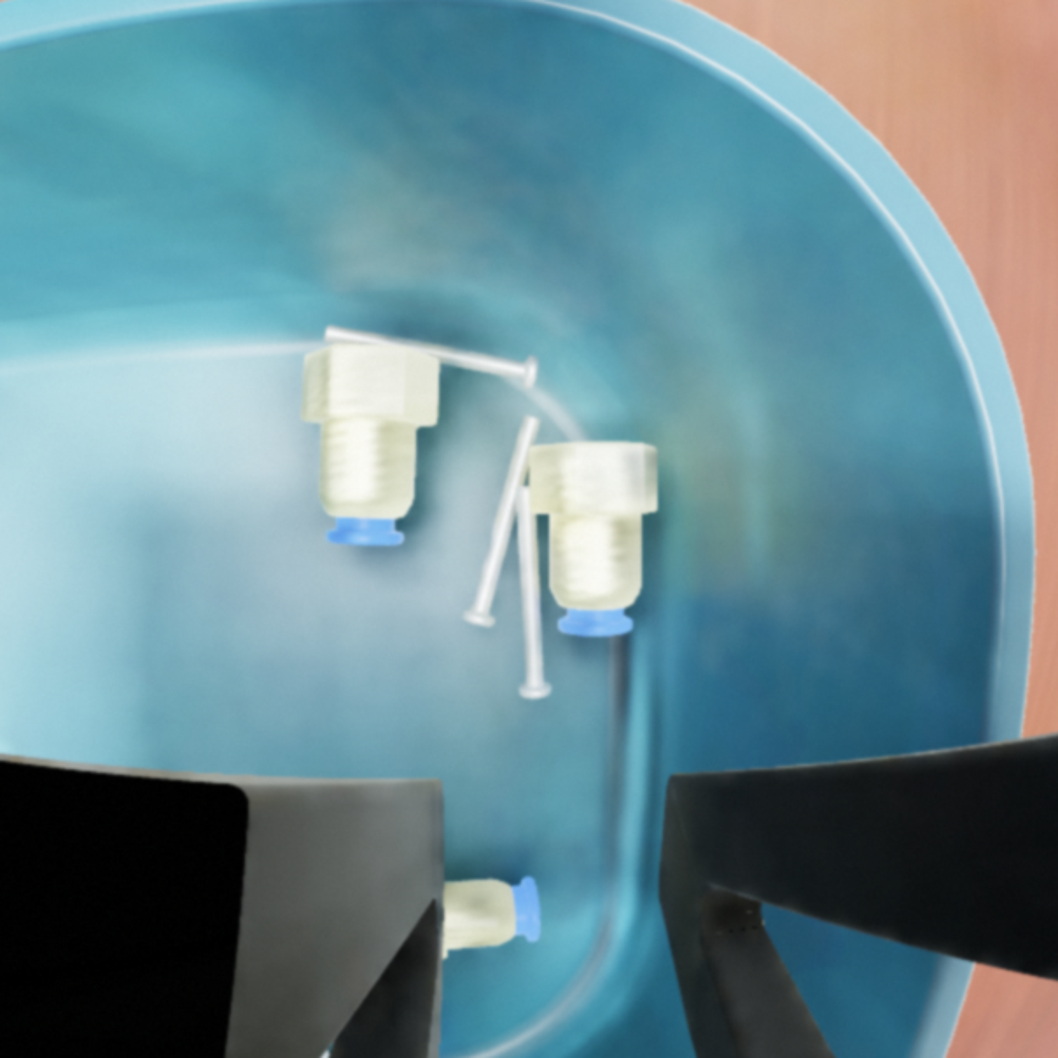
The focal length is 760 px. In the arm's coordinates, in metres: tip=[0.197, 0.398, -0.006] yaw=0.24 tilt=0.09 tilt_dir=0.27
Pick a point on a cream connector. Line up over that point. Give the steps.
Cream connector: at (373, 378)
Going straight down, the gripper lands at: (500, 721)
Gap right in the picture ≈ -0.019 m
Gap up in the picture ≈ 0.050 m
Picture right, in the arm's axes = (cos(yaw), sin(yaw)) = (cos(0.24), sin(0.24)) = (0.971, 0.238)
Picture up, in the arm's axes = (-sin(yaw), cos(yaw)) = (-0.238, 0.971)
Move = gap right × picture right + gap up × picture up = -0.019 × (0.971, 0.238) + 0.050 × (-0.238, 0.971) = (-0.030, 0.044) m
Goal = tip + move = (0.197, 0.398) + (-0.030, 0.044) = (0.167, 0.442) m
Length of the move = √((-0.030)² + 0.044²) = 0.053 m
Lined up to begin with (within 0.02 m)? 0.053 ≥ 0.02, so no
